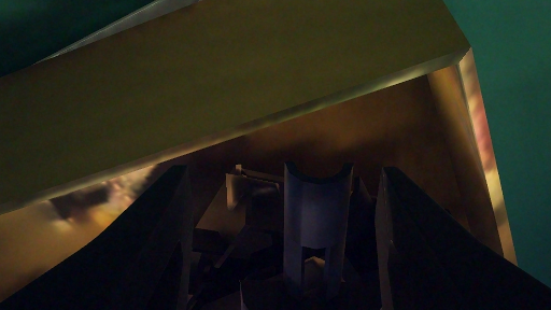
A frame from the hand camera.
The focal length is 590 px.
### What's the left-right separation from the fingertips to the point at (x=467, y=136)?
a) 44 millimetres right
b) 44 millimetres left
a

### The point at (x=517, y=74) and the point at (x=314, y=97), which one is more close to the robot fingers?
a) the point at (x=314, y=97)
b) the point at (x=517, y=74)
a

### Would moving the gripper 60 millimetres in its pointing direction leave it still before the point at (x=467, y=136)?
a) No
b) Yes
a

